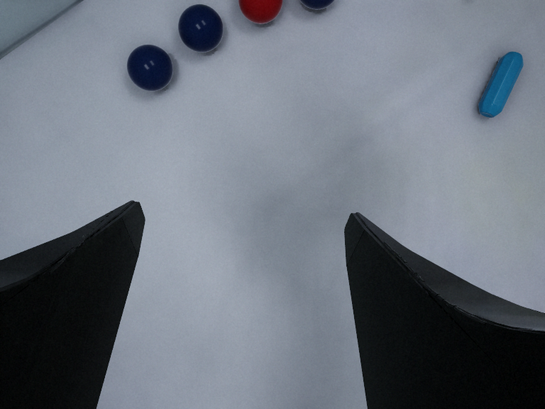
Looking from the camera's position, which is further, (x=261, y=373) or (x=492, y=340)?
(x=261, y=373)

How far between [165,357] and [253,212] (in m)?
0.141

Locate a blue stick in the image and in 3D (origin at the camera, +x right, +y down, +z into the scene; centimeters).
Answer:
(514, 63), at (18.8, -10.9, 33.8)

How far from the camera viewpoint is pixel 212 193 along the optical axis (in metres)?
0.354

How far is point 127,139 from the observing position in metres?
0.349

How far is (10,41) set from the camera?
1.108 feet

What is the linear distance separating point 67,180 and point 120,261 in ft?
0.832

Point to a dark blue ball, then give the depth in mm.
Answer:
(194, 33), 314 mm

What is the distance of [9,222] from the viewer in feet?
1.149

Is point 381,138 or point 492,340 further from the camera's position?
point 381,138

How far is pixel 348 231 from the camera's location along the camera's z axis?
15.0 centimetres

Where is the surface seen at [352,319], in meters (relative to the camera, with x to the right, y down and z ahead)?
(0.067, 0.096, 0.364)

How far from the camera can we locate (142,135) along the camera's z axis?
13.74 inches

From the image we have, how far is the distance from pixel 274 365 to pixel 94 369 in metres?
0.270

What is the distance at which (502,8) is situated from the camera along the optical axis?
13.85 inches

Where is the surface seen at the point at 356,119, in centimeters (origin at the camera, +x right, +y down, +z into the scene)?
(6.8, -6.9, 35.4)

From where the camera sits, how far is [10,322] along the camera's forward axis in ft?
0.246

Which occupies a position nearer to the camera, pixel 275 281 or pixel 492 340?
pixel 492 340

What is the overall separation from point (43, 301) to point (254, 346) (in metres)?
0.296
